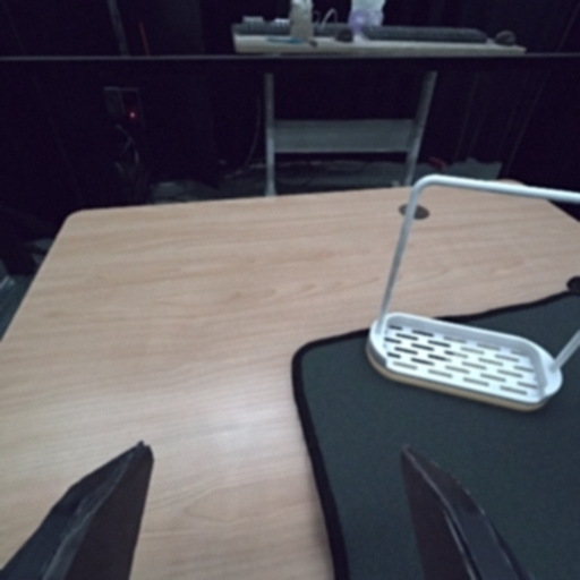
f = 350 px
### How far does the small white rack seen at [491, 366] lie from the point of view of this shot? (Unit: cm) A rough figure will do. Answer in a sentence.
The z-distance from the camera to the small white rack seen at [491, 366] is 33 centimetres.

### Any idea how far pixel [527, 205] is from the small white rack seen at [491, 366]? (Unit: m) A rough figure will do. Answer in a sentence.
The actual distance between pixel [527, 205] and the small white rack seen at [491, 366] is close to 0.40 metres.

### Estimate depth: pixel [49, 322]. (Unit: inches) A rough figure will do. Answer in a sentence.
Pixel [49, 322] appears at a camera distance of 15 inches.

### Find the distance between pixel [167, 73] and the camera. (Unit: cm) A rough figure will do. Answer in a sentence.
Relative to the camera, pixel [167, 73] sits at a depth of 103 centimetres.

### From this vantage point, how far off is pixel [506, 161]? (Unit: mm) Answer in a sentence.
Relative to the camera, pixel [506, 161] sits at a depth of 1451 millimetres.

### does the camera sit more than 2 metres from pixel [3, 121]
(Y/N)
N

